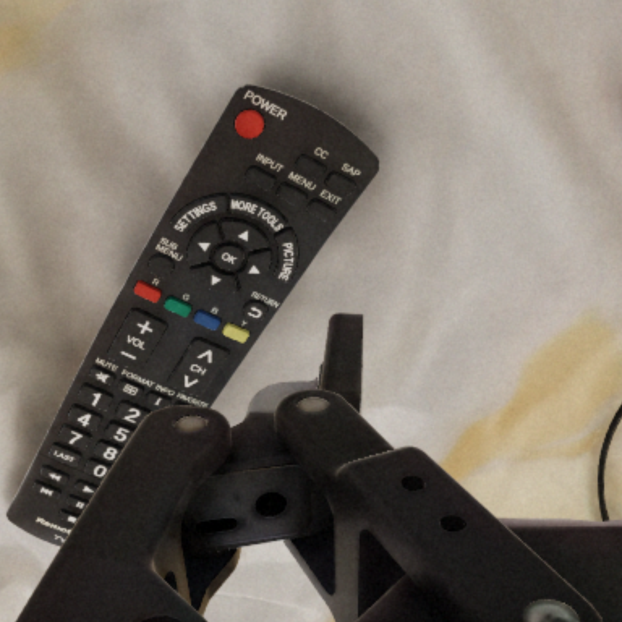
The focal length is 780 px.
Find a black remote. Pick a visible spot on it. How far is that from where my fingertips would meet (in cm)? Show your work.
Where the fingertips would meet: at (510, 348), depth: about 17.1 cm
Black remote: at (170, 313), depth: about 23.7 cm
Forward = object depth - fingertip depth = 23.7 - 17.1 = 6.6 cm
Right of the fingertips: about -9.2 cm
Down from the fingertips: about -1.7 cm
Total distance = sqrt(forward^2 + right^2 + down^2) = sqrt(6.6^2 + (-9.2)^2 + (-1.7)^2) = 11.4 cm
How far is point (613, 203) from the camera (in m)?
0.238
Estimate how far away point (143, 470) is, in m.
0.104
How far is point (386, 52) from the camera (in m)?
0.212
